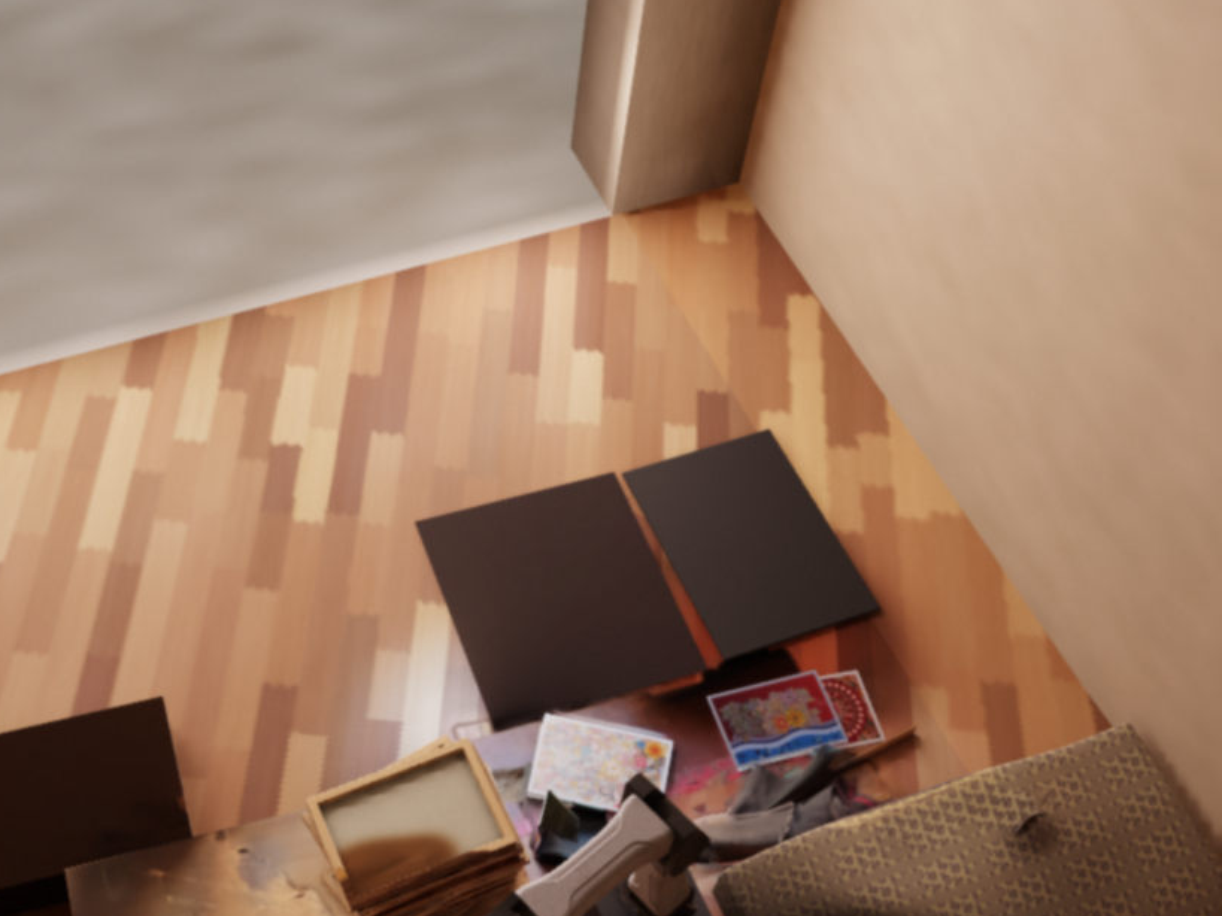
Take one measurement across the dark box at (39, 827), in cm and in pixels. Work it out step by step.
Real size ~ 25.3 cm
Endpoints: (17, 729), (56, 902)
Size in the image = sqrt((56 - 17)**2 + (902 - 729)**2) = 177 px
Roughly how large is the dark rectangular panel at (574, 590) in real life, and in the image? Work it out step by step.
Real size ~ 35.4 cm
Endpoints: (458, 635), (656, 559)
Size in the image = sqrt((656 - 458)**2 + (635 - 559)**2) = 212 px
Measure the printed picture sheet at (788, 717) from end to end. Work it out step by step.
Real size ~ 24.4 cm
Endpoints: (720, 732), (869, 701)
Size in the image = sqrt((869 - 720)**2 + (732 - 701)**2) = 152 px
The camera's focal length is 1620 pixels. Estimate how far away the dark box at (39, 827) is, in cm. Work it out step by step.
Depth = focal length * real size / size in the image = 1620 * 25.3 / 177 = 231.6 cm
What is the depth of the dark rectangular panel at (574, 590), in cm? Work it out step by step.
Depth = focal length * real size / size in the image = 1620 * 35.4 / 212 = 270.5 cm
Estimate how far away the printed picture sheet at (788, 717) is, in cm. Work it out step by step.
Depth = focal length * real size / size in the image = 1620 * 24.4 / 152 = 260.1 cm
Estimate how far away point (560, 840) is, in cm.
233.3
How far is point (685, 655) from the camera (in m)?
2.545
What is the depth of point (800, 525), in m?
2.685
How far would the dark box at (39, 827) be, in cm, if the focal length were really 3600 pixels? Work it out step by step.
Depth = focal length * real size / size in the image = 3600 * 25.3 / 177 = 514.6 cm
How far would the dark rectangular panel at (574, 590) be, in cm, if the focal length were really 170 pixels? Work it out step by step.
Depth = focal length * real size / size in the image = 170 * 35.4 / 212 = 28.4 cm
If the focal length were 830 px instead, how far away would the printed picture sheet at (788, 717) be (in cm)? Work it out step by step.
Depth = focal length * real size / size in the image = 830 * 24.4 / 152 = 133.2 cm
